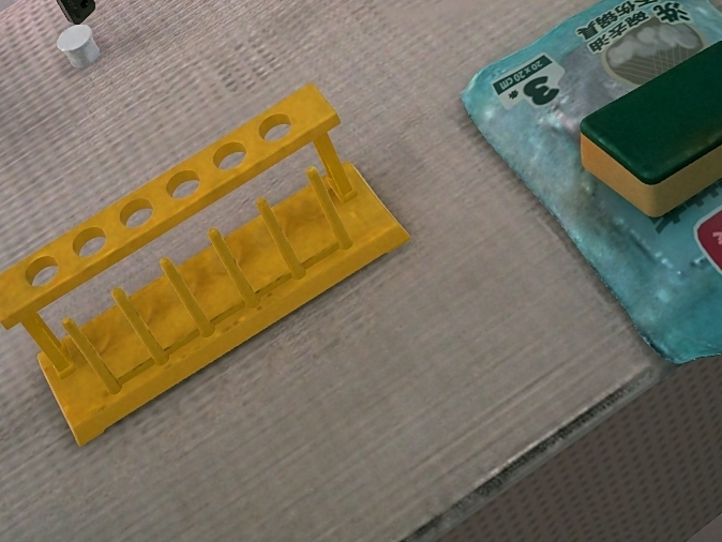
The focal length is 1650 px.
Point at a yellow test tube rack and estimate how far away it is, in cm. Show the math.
Location: (227, 276)
Endpoints: (38, 361), (352, 164)
Size in the image = √((352 − 38)² + (361 − 164)²) = 371 px
Actual size ≈ 22.0 cm
Distance = focal length × actual size ÷ size in the image = 1650 × 22.0 ÷ 371 = 97.8 cm
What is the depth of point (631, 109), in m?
0.917
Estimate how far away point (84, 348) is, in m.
0.939
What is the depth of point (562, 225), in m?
0.952
